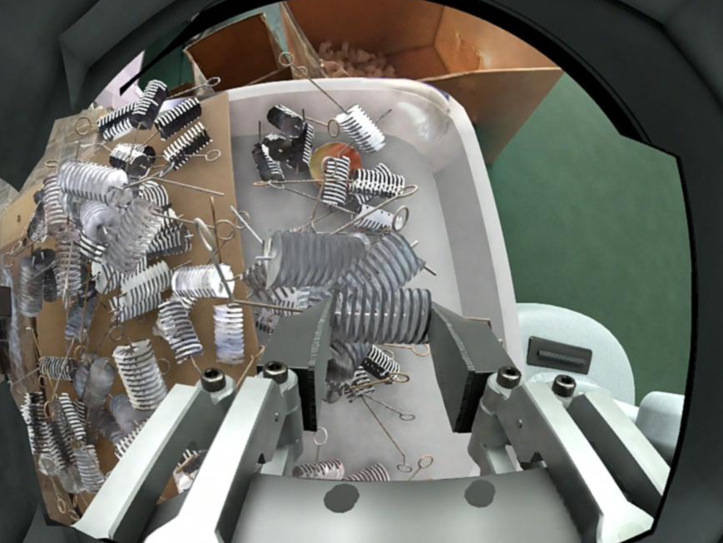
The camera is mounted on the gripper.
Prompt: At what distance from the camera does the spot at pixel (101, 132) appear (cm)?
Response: The distance from the camera to the spot at pixel (101, 132) is 20 centimetres.

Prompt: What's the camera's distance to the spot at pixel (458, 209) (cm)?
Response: The camera is separated from the spot at pixel (458, 209) by 27 centimetres.

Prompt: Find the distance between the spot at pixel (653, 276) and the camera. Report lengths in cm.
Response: The distance from the camera to the spot at pixel (653, 276) is 94 centimetres.

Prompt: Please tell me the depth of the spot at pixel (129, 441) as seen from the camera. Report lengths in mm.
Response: Looking through the camera, the spot at pixel (129, 441) is about 144 millimetres away.

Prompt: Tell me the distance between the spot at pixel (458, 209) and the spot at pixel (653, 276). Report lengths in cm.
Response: From the spot at pixel (458, 209) to the spot at pixel (653, 276) it is 121 centimetres.

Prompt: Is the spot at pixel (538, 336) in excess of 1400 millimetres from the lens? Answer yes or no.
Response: no

